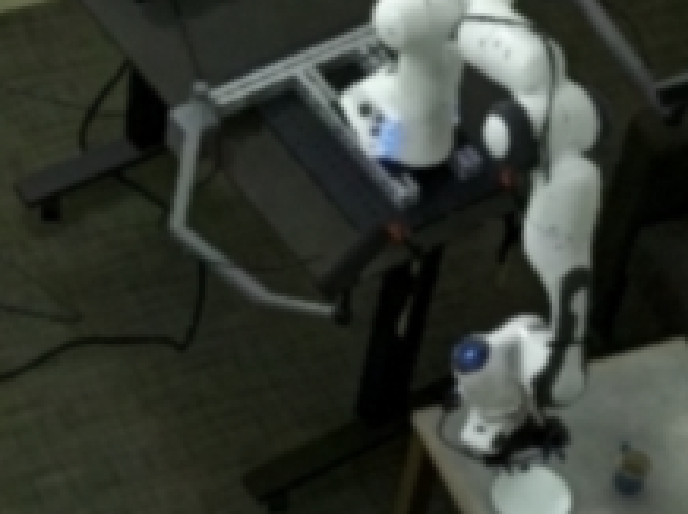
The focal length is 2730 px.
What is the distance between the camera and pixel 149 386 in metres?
5.433

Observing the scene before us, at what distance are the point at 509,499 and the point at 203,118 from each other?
0.867 metres

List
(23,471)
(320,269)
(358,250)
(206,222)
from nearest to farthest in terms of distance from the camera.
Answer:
(358,250) → (320,269) → (23,471) → (206,222)

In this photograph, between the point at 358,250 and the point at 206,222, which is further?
the point at 206,222

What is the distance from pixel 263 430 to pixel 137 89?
0.769m

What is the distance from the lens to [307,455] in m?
5.271

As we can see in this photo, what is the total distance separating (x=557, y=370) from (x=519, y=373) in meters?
0.086

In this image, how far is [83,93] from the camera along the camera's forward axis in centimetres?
593.1

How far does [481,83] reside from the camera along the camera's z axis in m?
5.030

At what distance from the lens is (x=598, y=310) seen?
18.272 ft

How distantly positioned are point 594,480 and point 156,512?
0.897 meters

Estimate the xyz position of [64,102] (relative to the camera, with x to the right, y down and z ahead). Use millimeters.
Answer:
(-602, -334, 5887)

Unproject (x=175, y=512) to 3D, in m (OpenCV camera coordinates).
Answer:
(-0.326, 0.493, 5.242)

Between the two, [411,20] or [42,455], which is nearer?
[411,20]

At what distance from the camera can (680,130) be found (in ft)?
17.084

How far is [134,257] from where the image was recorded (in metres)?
5.647

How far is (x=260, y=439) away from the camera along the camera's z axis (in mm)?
5380
